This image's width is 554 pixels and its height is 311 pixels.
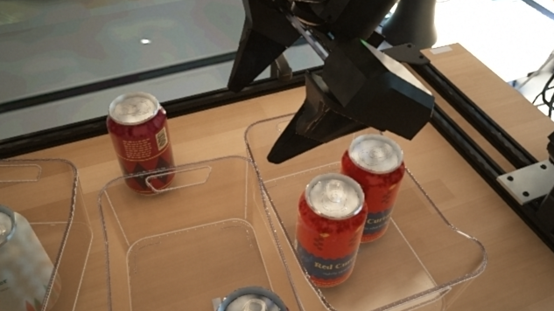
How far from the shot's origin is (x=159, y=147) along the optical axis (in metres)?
0.544

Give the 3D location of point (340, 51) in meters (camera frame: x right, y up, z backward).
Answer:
(0.034, 0.055, -0.251)

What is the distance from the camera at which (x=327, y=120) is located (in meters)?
0.295

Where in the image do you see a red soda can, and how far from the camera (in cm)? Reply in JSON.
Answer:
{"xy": [330, 248], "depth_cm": 44.7}

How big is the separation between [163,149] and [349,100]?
356mm

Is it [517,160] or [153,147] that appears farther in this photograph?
[517,160]

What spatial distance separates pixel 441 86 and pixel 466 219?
0.807 feet

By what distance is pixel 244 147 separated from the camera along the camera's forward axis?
66.2 cm

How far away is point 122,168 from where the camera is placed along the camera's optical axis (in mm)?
565

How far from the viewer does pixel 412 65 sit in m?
0.797

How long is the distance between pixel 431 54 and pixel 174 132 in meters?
0.465

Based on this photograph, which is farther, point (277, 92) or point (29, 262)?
point (277, 92)

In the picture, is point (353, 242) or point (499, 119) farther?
point (499, 119)

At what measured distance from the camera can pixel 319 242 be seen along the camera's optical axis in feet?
1.457

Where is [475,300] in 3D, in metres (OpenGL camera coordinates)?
(0.211, -0.154, -0.509)

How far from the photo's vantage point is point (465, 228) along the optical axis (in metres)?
0.574

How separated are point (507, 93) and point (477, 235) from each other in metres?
0.304

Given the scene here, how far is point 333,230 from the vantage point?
42.9cm
